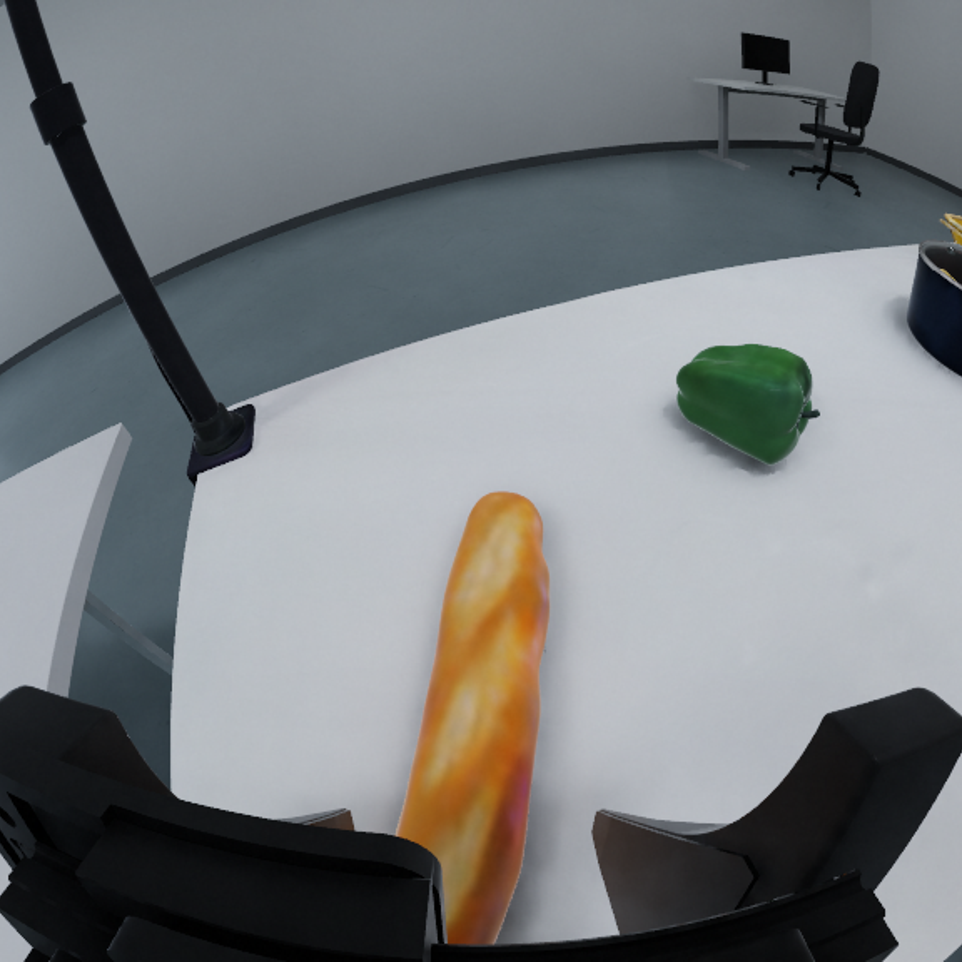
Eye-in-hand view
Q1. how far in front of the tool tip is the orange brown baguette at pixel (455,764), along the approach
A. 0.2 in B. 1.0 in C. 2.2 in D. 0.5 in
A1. C

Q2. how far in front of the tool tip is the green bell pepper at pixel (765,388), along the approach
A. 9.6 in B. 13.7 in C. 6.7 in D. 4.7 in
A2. C

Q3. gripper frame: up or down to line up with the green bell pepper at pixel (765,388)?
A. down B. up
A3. B

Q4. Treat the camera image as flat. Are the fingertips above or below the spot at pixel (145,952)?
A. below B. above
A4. B

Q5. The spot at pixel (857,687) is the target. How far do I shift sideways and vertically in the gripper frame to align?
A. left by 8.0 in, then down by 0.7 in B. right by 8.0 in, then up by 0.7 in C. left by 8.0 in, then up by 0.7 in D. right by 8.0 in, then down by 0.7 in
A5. D

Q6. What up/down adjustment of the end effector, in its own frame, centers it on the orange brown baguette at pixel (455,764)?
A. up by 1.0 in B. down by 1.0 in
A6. B

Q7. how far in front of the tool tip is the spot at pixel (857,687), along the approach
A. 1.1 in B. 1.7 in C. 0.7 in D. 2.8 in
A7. D

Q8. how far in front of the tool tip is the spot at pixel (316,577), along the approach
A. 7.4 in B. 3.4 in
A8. A

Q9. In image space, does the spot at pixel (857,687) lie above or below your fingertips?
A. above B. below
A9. A

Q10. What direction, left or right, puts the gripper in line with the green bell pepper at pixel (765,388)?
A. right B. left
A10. A

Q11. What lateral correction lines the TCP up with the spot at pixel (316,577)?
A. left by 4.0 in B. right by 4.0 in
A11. A

